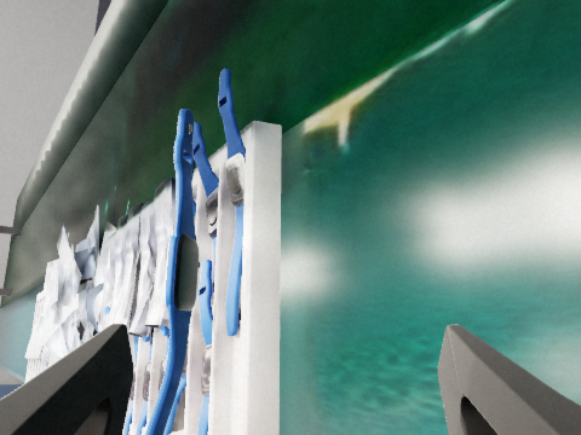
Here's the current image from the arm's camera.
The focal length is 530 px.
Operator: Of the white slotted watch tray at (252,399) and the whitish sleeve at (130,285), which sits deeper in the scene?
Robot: the whitish sleeve
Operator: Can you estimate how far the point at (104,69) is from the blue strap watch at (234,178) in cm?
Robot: about 105.4 cm
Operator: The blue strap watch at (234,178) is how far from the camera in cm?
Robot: about 50.2 cm
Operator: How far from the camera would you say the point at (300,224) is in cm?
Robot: about 44.2 cm
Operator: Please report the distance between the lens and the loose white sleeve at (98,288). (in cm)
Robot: about 87.9 cm
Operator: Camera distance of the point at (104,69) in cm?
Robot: about 139.9 cm
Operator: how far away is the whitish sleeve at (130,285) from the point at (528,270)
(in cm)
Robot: about 55.2 cm
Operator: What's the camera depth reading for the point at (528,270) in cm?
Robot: about 25.5 cm
